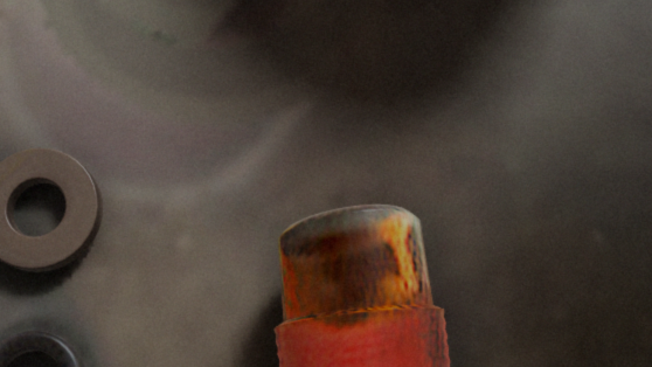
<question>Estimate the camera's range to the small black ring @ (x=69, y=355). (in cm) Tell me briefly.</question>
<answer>Around 18.3 cm.</answer>
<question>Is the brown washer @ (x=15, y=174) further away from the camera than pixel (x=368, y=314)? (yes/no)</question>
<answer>yes</answer>
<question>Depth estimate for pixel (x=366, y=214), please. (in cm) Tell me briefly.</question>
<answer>Around 16.4 cm.</answer>
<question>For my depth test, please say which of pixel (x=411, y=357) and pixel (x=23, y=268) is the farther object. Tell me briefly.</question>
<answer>I think pixel (x=23, y=268).</answer>
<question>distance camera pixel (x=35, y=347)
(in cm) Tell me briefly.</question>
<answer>About 18.3 cm from the camera.</answer>
